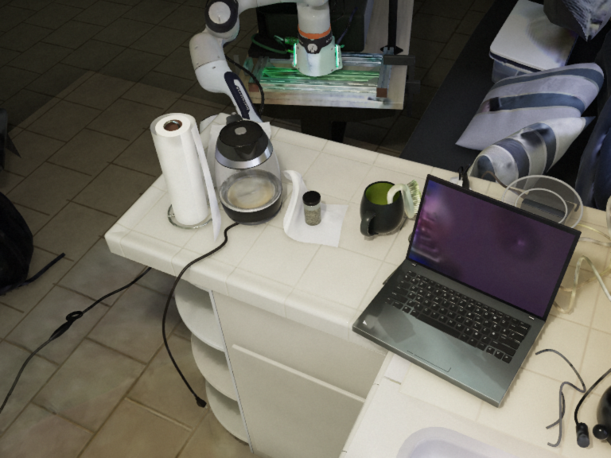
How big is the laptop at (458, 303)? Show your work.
Actual size ~ 37.0 cm
Edge pixels: (425, 370), (508, 204)
Size in the image = sqrt((508 - 425)**2 + (370 - 204)**2) = 186 px
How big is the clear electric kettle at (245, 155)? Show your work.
Actual size ~ 25.5 cm
Edge pixels: (241, 116), (253, 222)
Size in the image = sqrt((253 - 241)**2 + (222 - 116)**2) = 107 px
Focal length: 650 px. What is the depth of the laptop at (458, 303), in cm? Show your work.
Depth = focal length * actual size / size in the image = 650 * 37.0 / 186 = 129.3 cm
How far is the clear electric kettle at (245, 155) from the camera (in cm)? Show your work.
Depth = focal length * actual size / size in the image = 650 * 25.5 / 107 = 154.9 cm
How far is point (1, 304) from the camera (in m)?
2.71
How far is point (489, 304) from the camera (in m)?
1.38
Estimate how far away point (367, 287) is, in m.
1.46
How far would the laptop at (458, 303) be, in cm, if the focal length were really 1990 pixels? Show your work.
Depth = focal length * actual size / size in the image = 1990 * 37.0 / 186 = 395.9 cm
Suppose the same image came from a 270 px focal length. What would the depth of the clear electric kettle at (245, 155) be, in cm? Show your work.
Depth = focal length * actual size / size in the image = 270 * 25.5 / 107 = 64.3 cm
